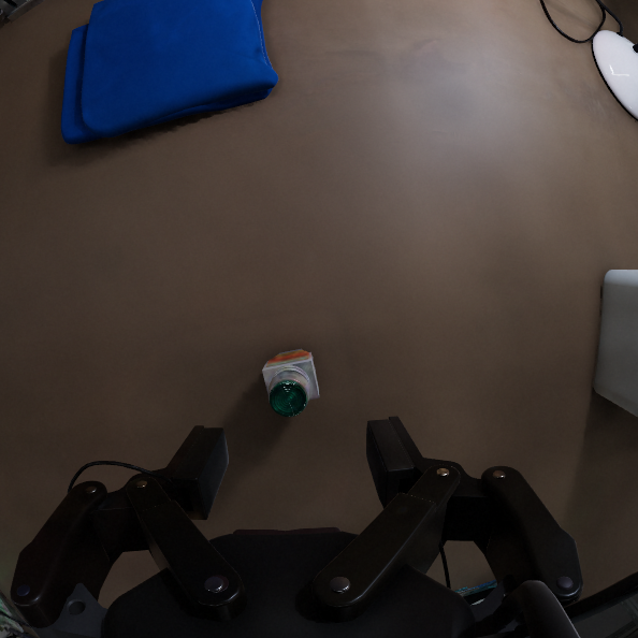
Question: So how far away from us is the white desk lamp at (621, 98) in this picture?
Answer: About 25 cm.

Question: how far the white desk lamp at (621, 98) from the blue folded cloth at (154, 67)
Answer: 51 cm or so.

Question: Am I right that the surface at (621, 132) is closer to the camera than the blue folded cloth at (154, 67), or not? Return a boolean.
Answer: False

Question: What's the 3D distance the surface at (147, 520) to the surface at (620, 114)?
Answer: Around 55 cm.

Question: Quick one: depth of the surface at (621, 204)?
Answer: 28 cm from the camera.

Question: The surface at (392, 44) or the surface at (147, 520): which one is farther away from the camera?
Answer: The surface at (392, 44) is the more distant one.

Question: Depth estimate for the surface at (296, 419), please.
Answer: The surface at (296, 419) sits about 30 cm away.

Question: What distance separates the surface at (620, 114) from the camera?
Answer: That's 27 cm.

